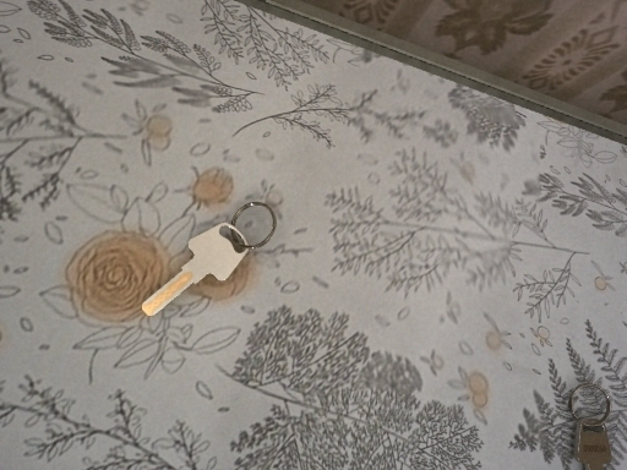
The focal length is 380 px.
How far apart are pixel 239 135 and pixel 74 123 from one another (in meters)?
0.073

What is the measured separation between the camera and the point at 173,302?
0.545ft

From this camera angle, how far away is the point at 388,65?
229mm

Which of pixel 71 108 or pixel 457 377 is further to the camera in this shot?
pixel 457 377

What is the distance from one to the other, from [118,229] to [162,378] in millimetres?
67

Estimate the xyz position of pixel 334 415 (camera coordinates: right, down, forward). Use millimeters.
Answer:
(10, 82, 174)

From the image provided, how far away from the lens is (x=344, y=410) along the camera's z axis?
0.576 ft

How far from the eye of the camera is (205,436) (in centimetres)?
15.8

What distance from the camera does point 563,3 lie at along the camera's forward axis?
222 millimetres

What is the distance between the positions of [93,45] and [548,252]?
10.63 inches

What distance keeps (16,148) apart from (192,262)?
8.9 centimetres

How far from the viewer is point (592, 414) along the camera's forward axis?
211 mm

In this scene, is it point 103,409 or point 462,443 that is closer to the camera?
point 103,409

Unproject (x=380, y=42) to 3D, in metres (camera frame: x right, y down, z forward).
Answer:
(0.045, -0.129, 0.256)

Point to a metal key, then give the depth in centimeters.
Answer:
(211, 246), 17.2 centimeters

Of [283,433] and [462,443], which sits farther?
[462,443]

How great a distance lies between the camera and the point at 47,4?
0.594 feet

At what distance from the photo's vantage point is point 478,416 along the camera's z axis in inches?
7.59
